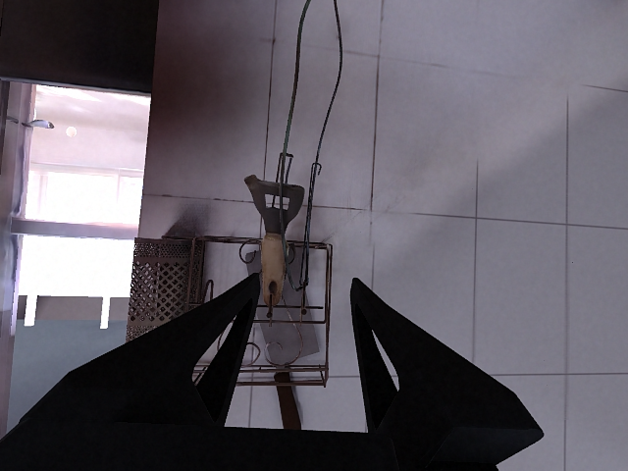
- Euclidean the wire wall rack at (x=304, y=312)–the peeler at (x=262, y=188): 13.8 cm
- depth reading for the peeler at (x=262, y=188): 19.5 cm
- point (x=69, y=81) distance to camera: 50.5 cm
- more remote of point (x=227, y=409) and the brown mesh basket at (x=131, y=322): the brown mesh basket at (x=131, y=322)
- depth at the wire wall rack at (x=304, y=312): 20.5 cm
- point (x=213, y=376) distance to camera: 8.3 cm
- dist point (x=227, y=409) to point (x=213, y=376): 1.5 cm
